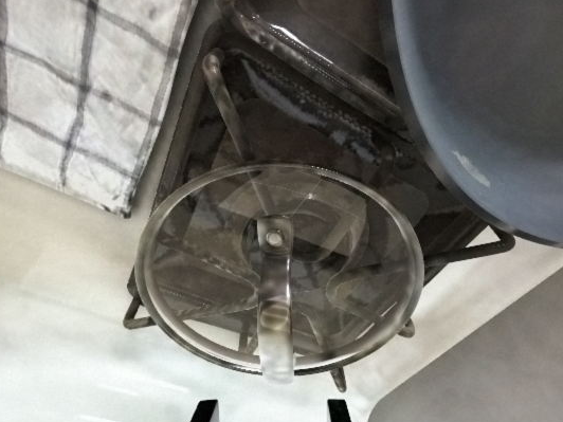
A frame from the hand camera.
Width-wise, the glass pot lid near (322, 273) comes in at 7 in.
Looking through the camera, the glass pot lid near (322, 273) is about 5 in away.
